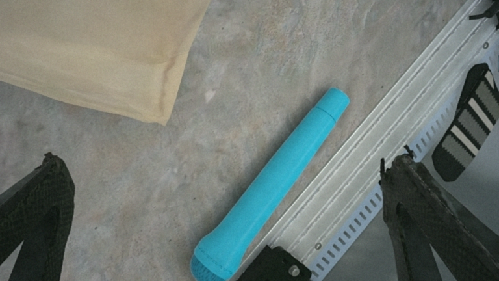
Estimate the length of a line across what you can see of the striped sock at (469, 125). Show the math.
True size: about 16.0 cm
Endpoints: (445, 182), (492, 74)
Size in the image = sqrt((492 - 445)^2 + (182 - 74)^2) = 118 px
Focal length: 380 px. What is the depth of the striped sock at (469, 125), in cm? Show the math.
Distance from the camera = focal length * true size / size in the image = 380 * 16.0 / 118 = 51.5 cm
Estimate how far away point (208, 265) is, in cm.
36.4
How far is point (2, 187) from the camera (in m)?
0.303
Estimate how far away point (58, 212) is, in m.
0.102
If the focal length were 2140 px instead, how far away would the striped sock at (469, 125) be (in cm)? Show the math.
Distance from the camera = focal length * true size / size in the image = 2140 * 16.0 / 118 = 290.2 cm
